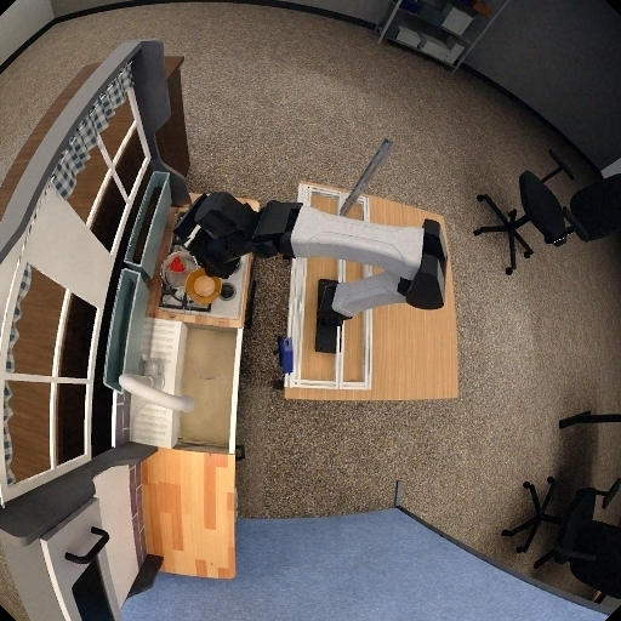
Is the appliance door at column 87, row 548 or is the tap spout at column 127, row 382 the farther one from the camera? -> the tap spout
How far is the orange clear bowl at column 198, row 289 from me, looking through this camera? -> 24.6 in
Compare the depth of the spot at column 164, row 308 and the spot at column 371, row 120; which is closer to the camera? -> the spot at column 164, row 308
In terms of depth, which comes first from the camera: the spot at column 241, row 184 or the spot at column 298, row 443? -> the spot at column 298, row 443
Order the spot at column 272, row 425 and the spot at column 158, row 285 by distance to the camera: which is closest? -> the spot at column 158, row 285
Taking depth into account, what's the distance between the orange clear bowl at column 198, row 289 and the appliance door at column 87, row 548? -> 21.5 in
